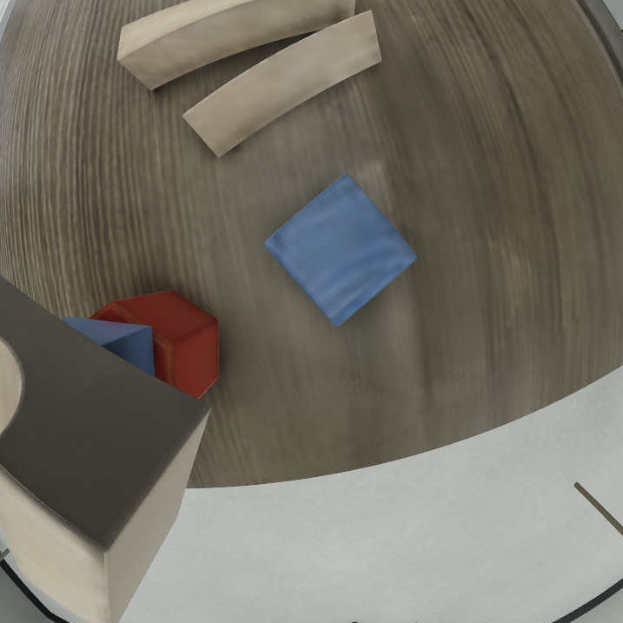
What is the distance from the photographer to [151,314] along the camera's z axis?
8.1 cm

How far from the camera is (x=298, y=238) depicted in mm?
78

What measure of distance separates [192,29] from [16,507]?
0.131 metres

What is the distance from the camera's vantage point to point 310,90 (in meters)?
0.095

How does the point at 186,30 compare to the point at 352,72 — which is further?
the point at 352,72

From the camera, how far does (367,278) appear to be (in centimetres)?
7.9

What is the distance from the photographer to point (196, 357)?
9.1cm

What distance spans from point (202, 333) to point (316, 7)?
0.416 ft

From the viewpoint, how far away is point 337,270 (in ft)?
0.258

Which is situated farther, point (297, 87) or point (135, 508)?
point (297, 87)

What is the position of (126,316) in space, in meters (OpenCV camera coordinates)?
(-0.048, 0.002, 0.073)

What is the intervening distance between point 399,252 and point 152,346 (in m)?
0.067

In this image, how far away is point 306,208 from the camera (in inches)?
3.03

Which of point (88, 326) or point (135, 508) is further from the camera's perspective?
point (88, 326)

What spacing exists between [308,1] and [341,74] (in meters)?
0.033

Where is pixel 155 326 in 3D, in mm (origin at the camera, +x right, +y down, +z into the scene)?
(-41, 4, 77)

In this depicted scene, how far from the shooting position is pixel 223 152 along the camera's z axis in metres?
0.102
